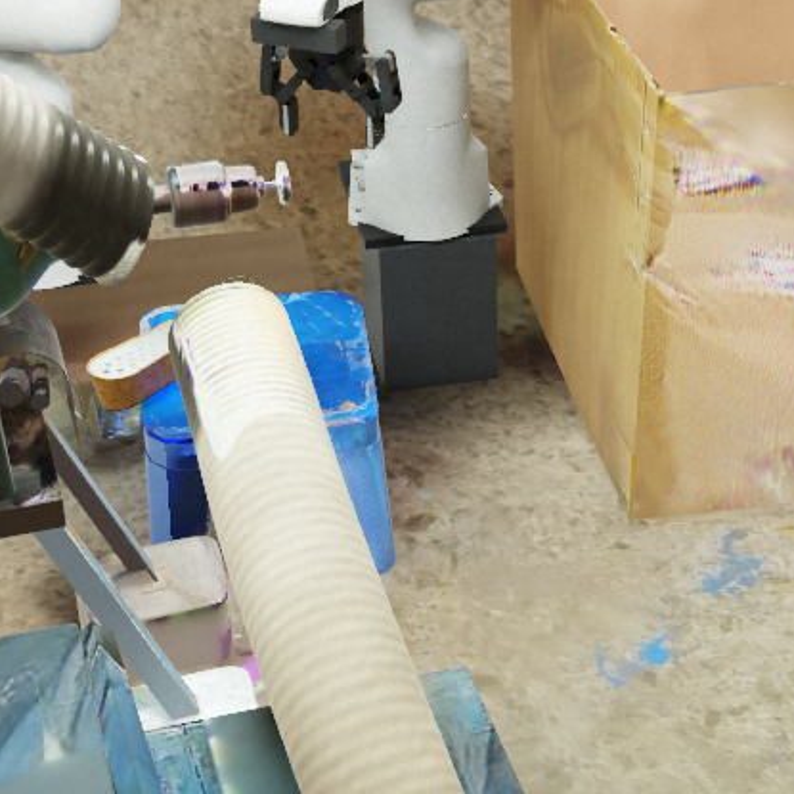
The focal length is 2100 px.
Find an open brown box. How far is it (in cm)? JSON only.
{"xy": [770, 159], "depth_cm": 210.8}
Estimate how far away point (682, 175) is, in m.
2.109
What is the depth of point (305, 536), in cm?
155.4
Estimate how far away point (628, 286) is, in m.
2.227
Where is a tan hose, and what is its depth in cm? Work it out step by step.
Pixel: (312, 548)
Edge pixels: (214, 522), (342, 476)
Apparent span = sqrt((342 - 214)^2 + (522 - 476)^2) = 136 px
Actual span ≈ 10.5 cm
Depth = focal length * actual span / apparent span = 2100 * 10.5 / 136 = 162.1 cm
